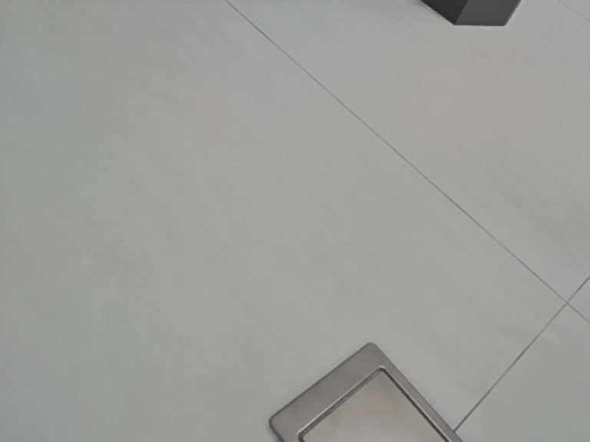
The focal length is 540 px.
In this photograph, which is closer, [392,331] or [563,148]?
[392,331]

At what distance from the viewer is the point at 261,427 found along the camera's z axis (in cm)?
37.4

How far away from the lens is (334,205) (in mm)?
543

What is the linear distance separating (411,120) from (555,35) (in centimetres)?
54.5

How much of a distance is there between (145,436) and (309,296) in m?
0.172

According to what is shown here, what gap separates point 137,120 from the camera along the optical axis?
0.540 metres

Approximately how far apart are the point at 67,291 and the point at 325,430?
0.212 m

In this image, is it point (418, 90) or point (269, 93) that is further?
point (418, 90)

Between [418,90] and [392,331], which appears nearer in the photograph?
[392,331]

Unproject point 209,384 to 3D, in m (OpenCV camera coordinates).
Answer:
(-0.061, 0.116, 0.384)

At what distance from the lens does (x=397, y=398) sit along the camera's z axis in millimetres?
417

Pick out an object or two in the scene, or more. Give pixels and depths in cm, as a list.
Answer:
- grey square panel [300, 418]: 38.3 cm

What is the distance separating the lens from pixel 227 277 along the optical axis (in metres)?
0.448

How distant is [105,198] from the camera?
46.4 cm

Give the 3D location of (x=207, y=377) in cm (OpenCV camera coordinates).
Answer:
(-6.2, 11.2, 38.7)

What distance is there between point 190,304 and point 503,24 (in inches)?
33.14

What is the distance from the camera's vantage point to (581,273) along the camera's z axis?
58.8 centimetres

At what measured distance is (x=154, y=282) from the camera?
424 millimetres
